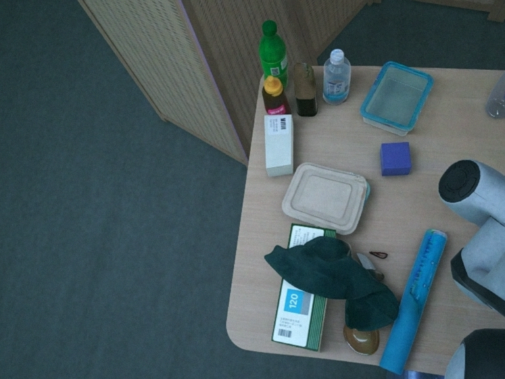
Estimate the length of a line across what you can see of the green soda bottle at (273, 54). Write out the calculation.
True span ≈ 5.7 cm
Edges: (260, 57), (285, 53)
Apparent span = √((285 − 260)² + (57 − 53)²) = 25 px
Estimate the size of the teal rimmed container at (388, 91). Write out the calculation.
True span ≈ 12.1 cm
Edges: (372, 85), (422, 107)
Apparent span = √((422 − 372)² + (107 − 85)²) = 55 px
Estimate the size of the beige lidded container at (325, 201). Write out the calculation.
True span ≈ 16.5 cm
Edges: (289, 183), (362, 208)
Apparent span = √((362 − 289)² + (208 − 183)²) = 77 px
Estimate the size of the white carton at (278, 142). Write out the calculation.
True span ≈ 13.8 cm
Edges: (278, 115), (280, 174)
Apparent span = √((280 − 278)² + (174 − 115)²) = 59 px
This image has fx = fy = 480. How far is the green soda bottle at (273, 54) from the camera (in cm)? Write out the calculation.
Depth = focal length × true span ÷ apparent span = 480 × 5.7 ÷ 25 = 109.4 cm
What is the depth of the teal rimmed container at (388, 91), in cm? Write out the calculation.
Depth = focal length × true span ÷ apparent span = 480 × 12.1 ÷ 55 = 105.6 cm
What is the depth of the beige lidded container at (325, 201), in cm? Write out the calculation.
Depth = focal length × true span ÷ apparent span = 480 × 16.5 ÷ 77 = 102.9 cm
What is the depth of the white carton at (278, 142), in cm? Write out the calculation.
Depth = focal length × true span ÷ apparent span = 480 × 13.8 ÷ 59 = 112.3 cm
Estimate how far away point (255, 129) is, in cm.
117.9
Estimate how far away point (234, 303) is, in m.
1.047
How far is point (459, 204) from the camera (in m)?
0.698
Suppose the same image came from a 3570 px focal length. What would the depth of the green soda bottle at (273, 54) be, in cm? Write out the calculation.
Depth = focal length × true span ÷ apparent span = 3570 × 5.7 ÷ 25 = 814.0 cm
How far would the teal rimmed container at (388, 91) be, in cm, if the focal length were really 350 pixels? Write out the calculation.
Depth = focal length × true span ÷ apparent span = 350 × 12.1 ÷ 55 = 77.0 cm
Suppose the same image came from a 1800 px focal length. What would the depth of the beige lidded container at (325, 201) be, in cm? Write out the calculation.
Depth = focal length × true span ÷ apparent span = 1800 × 16.5 ÷ 77 = 385.7 cm
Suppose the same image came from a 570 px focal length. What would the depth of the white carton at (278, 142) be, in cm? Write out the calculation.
Depth = focal length × true span ÷ apparent span = 570 × 13.8 ÷ 59 = 133.3 cm
